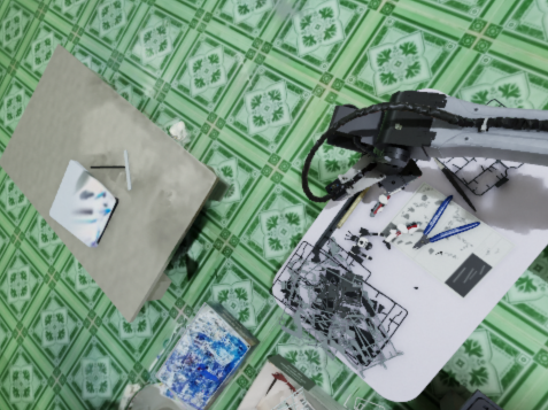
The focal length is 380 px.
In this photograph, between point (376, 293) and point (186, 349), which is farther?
point (186, 349)

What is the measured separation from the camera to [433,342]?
763 mm

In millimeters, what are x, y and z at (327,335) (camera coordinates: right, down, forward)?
(117, 285, 804)

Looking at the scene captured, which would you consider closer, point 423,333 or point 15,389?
point 423,333

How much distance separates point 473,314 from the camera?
74.6 centimetres

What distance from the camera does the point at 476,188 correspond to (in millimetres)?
774

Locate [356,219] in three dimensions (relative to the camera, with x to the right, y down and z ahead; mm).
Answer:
(187, 35, 860)

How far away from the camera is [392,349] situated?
2.587 ft

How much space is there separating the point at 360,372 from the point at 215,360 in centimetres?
53.7

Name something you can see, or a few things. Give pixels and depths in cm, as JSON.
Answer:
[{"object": "grey runner", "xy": [296, 316], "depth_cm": 83.2}, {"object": "black runner", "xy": [357, 260], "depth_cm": 83.5}, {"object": "instruction sheet", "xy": [450, 269], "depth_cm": 77.2}, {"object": "blue-and-white box", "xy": [198, 353], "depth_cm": 117.6}]

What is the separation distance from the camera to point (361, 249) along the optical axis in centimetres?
84.5

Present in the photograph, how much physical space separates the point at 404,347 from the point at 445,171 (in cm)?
37.7

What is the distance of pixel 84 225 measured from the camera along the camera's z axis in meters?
1.203

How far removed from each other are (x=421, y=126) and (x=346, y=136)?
12.0cm

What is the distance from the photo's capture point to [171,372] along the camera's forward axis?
1193 mm

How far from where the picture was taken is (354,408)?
1034 mm

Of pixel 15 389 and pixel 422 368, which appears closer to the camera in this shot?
pixel 422 368

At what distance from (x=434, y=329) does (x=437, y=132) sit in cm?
48.9
